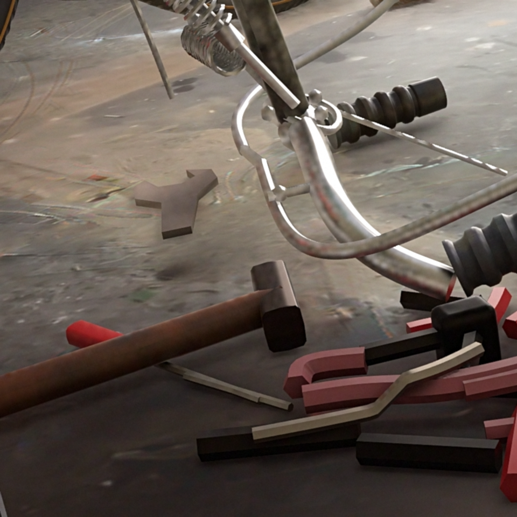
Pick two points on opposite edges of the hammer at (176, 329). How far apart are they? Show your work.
True size ~ 15.3 cm
Endpoints: (37, 363), (297, 301)
Size in pixels = sqrt((297 - 37)**2 + (363 - 301)**2) = 267 px
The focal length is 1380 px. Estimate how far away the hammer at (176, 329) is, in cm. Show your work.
Distance from the camera = focal length * true size / size in pixels = 1380 * 15.3 / 267 = 79.1 cm
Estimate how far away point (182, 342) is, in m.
0.802
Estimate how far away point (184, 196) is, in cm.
108.9
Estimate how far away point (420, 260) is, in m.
0.746
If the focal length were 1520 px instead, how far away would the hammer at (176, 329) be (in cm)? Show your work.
Distance from the camera = focal length * true size / size in pixels = 1520 * 15.3 / 267 = 87.1 cm
